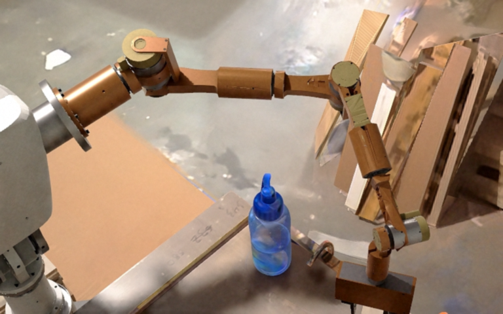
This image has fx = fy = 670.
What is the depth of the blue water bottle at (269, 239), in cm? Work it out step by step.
Real span ~ 9.1 cm
Opposite edges: (250, 241), (290, 238)
Span in pixels = sqrt((290 - 250)**2 + (241 - 238)**2) = 40 px
Depth = focal length * real span / span in pixels = 670 * 9.1 / 40 = 152.4 cm
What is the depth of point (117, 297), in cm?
157.0
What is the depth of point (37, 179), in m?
1.307
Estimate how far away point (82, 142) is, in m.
1.319
